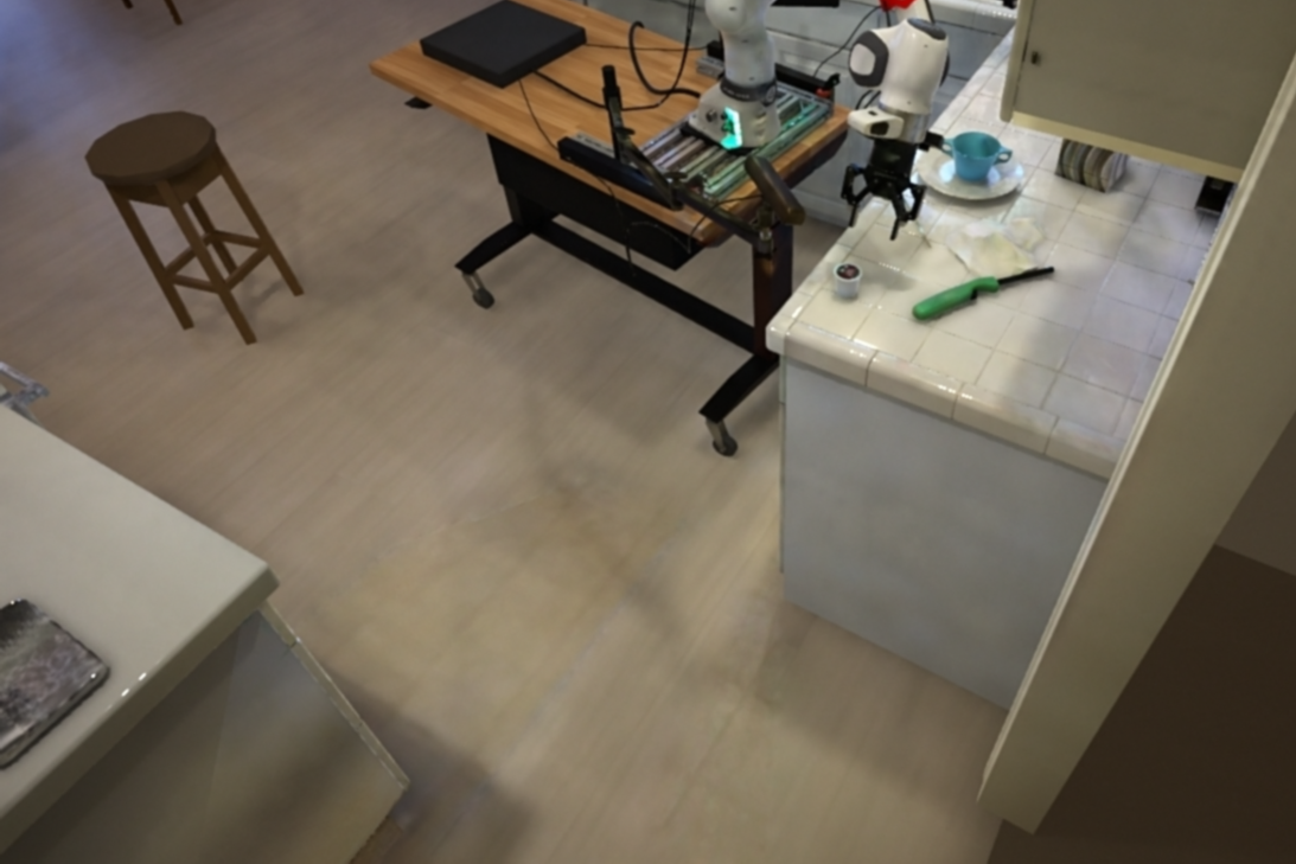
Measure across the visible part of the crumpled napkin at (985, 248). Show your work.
Real span ≈ 15.7 cm
Edge pixels: (952, 250), (1035, 246)
Span in pixels = sqrt((1035 - 952)^2 + (250 - 246)^2) = 83 px
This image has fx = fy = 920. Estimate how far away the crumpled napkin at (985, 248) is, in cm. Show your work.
Distance from the camera = focal length * real span / span in pixels = 920 * 15.7 / 83 = 174.0 cm
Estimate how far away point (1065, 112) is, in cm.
112.5
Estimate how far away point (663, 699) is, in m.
2.116
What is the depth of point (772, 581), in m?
2.324
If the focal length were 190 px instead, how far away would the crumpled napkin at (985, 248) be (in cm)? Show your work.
Distance from the camera = focal length * real span / span in pixels = 190 * 15.7 / 83 = 35.9 cm
